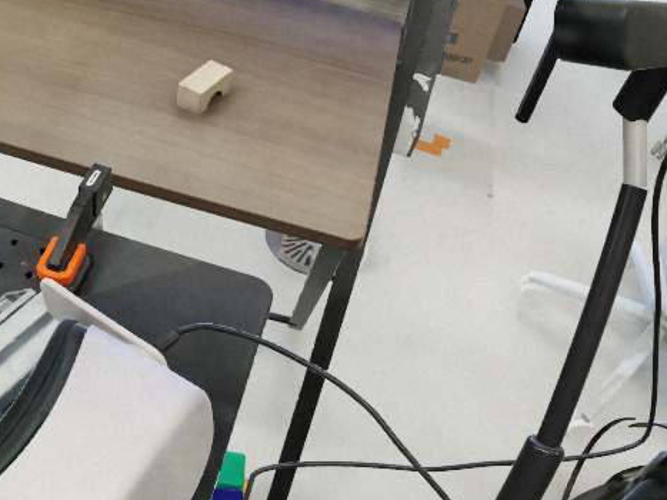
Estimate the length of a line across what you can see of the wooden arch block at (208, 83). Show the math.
Physical size ≈ 7.0 cm
Edge pixels: (179, 107), (228, 67)
Size in the image = √((228 - 179)² + (107 - 67)²) = 63 px
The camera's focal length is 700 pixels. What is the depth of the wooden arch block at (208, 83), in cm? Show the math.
Depth = focal length · physical size / size in the image = 700 · 7.0 / 63 = 77.8 cm
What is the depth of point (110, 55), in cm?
78.1
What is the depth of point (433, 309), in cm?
153.0
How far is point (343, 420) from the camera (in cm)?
128.1
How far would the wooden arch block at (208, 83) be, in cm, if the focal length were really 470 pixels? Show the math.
Depth = focal length · physical size / size in the image = 470 · 7.0 / 63 = 52.2 cm
